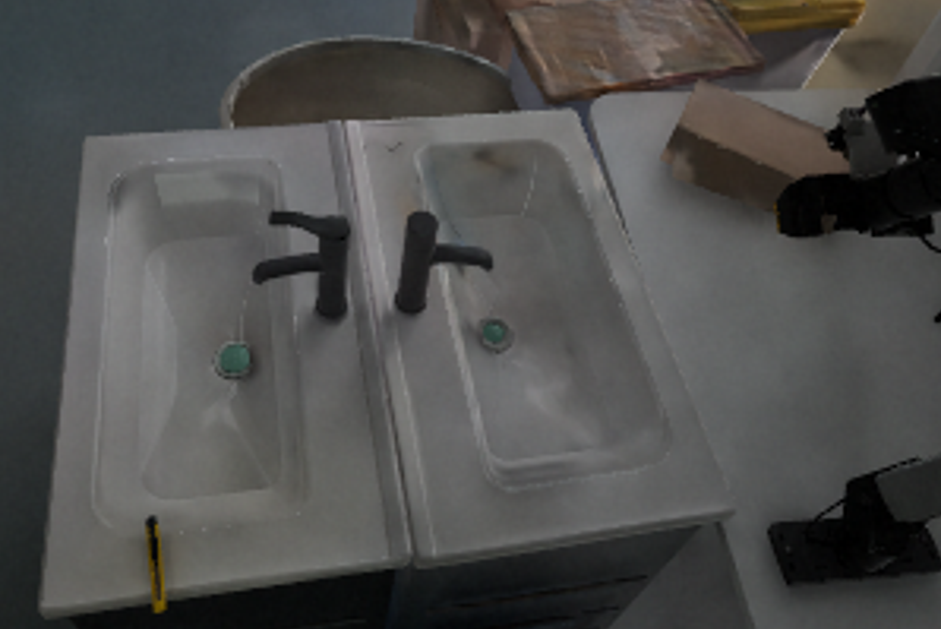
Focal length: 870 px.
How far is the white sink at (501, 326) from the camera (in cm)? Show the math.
Real size ≈ 40.5 cm
Opposite edges: (378, 346), (653, 302)
Apparent size = √((653 − 378)² + (346 − 302)²) = 278 px
Depth = focal length × real size ÷ apparent size = 870 × 40.5 ÷ 278 = 126.7 cm
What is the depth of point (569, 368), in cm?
130.3
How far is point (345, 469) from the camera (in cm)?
106.0
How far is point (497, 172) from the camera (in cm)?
144.6
